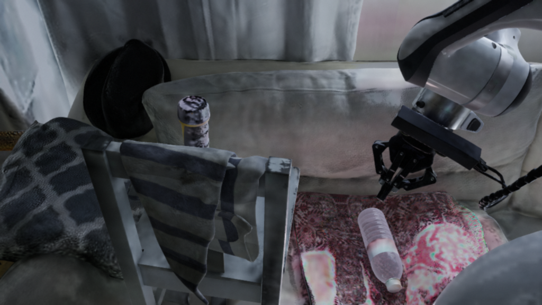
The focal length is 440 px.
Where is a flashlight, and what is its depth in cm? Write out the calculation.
Pixel: (199, 139)
Endpoints: (182, 134), (207, 132)
Size in pixels = √((207 − 182)² + (134 − 132)²) = 25 px
Real size ≈ 4.2 cm
Depth = focal length × real size ÷ size in pixels = 440 × 4.2 ÷ 25 = 73.9 cm
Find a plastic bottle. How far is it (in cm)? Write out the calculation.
Pixel: (385, 248)
Endpoints: (366, 249), (393, 240)
Size in pixels = √((393 − 366)² + (249 − 240)²) = 28 px
Real size ≈ 6.1 cm
Depth = focal length × real size ÷ size in pixels = 440 × 6.1 ÷ 28 = 95.9 cm
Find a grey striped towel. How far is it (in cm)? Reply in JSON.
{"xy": [175, 182], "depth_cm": 53.5}
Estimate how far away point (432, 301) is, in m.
0.815
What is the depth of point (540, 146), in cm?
109.0
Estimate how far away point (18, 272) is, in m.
0.752
